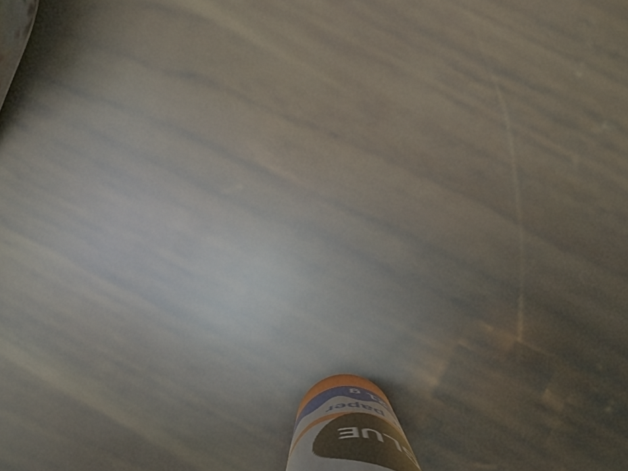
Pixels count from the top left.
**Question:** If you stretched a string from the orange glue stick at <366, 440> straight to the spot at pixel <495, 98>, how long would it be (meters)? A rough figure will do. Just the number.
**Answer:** 0.10

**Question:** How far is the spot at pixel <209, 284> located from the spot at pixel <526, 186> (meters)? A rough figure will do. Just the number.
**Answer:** 0.09

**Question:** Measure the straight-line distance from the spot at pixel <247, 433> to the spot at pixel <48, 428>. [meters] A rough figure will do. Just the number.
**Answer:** 0.05

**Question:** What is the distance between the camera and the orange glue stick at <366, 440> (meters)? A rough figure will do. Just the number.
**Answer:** 0.09

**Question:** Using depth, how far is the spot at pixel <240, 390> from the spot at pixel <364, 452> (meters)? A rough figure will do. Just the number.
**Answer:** 0.07

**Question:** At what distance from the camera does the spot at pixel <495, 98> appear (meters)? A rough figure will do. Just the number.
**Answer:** 0.15

